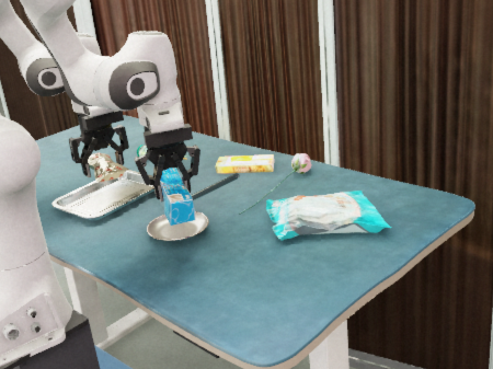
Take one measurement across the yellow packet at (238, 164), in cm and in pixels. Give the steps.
Real span: about 15.0 cm
Opposite edges: (215, 165), (273, 163)
Apparent span = sqrt((273 - 215)^2 + (165 - 163)^2) = 58 px
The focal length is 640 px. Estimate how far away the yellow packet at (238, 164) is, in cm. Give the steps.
Depth = focal length * real span / apparent span = 640 * 15.0 / 58 = 165.5 cm
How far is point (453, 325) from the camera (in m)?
1.740
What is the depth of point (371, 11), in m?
1.521
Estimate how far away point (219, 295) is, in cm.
114.9
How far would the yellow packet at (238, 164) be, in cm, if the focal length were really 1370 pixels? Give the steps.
Depth = focal length * real span / apparent span = 1370 * 15.0 / 58 = 354.3 cm
